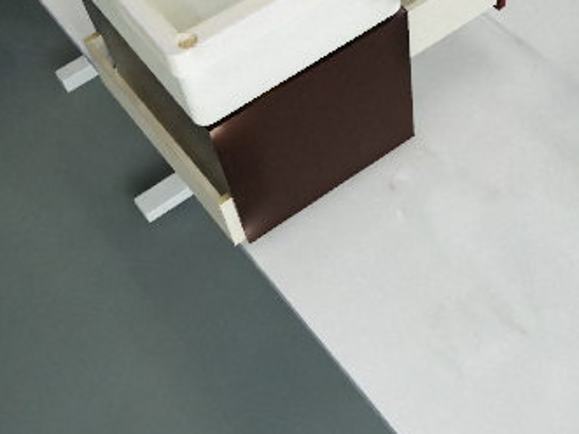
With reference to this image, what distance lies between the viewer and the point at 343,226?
0.99 m

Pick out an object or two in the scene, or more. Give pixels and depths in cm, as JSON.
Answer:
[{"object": "cream box", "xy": [238, 37], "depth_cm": 76.0}]

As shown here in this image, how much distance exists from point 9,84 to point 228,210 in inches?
59.11

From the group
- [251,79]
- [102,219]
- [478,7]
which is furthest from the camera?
[102,219]

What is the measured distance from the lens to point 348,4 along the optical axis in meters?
0.81

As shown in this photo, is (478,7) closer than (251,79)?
No

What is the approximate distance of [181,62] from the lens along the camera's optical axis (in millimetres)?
745

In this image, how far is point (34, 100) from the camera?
2.20 meters

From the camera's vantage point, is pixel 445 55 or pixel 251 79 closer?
pixel 251 79

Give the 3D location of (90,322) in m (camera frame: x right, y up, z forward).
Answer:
(-0.414, -0.218, 1.834)

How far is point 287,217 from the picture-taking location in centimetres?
100.2

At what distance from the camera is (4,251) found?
1.96 m

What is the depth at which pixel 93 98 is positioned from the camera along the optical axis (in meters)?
2.17

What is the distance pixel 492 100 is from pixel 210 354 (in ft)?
2.99

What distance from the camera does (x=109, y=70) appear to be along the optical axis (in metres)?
1.05

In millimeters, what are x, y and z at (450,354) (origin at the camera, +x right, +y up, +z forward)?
(164, -139, 891)

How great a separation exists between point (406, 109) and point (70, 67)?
4.605 feet

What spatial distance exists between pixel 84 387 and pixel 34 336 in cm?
17.2
